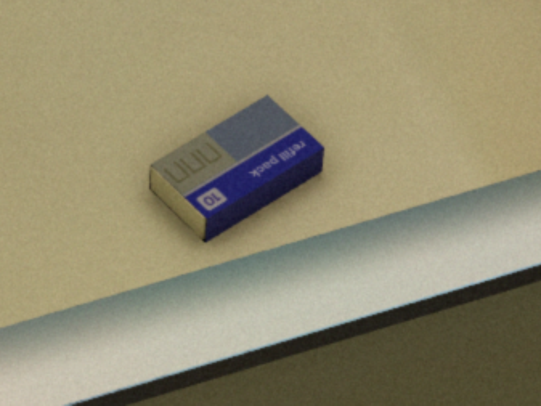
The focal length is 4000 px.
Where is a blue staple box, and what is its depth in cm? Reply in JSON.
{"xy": [243, 158], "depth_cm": 142.9}
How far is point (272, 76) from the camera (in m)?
1.476
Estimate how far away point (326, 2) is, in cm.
150.1
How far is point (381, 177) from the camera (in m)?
1.444
